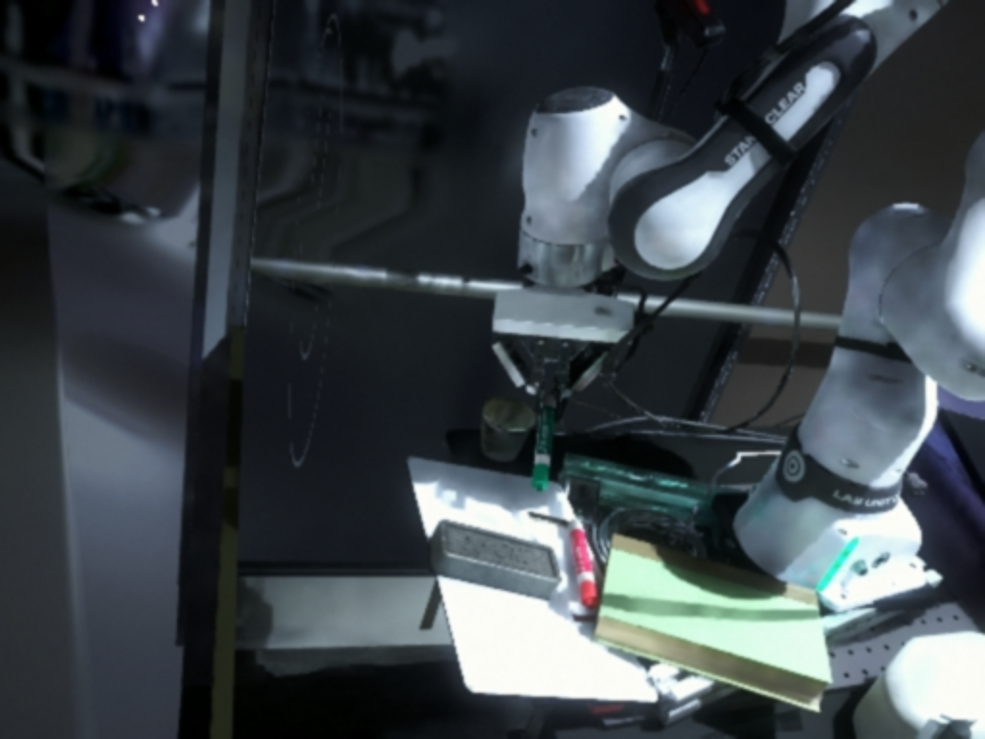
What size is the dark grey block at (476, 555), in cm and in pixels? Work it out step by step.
Physical span ≈ 13.3 cm
Edges: (429, 544), (561, 577)
Apparent span = √((561 - 429)² + (577 - 544)²) = 136 px
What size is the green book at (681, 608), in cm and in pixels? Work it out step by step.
Physical span ≈ 21.8 cm
Edges: (602, 583), (827, 654)
Apparent span = √((827 - 602)² + (654 - 583)²) = 236 px
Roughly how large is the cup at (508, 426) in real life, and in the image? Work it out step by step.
Physical span ≈ 8.6 cm
Edges: (508, 396), (508, 463)
Apparent span = 463 - 396 = 67 px
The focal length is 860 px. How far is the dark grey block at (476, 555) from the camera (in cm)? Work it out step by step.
Depth = focal length · physical span / apparent span = 860 · 13.3 / 136 = 84.1 cm
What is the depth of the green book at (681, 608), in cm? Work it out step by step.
Depth = focal length · physical span / apparent span = 860 · 21.8 / 236 = 79.4 cm
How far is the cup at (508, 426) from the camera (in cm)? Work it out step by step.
Depth = focal length · physical span / apparent span = 860 · 8.6 / 67 = 110.4 cm
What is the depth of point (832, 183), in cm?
178.6
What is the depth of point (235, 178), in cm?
122.8
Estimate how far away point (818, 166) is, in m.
1.73
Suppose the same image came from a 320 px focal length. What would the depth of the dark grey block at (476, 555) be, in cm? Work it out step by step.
Depth = focal length · physical span / apparent span = 320 · 13.3 / 136 = 31.3 cm
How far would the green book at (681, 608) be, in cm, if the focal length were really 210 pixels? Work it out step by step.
Depth = focal length · physical span / apparent span = 210 · 21.8 / 236 = 19.4 cm
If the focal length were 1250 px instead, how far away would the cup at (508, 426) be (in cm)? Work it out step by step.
Depth = focal length · physical span / apparent span = 1250 · 8.6 / 67 = 160.4 cm
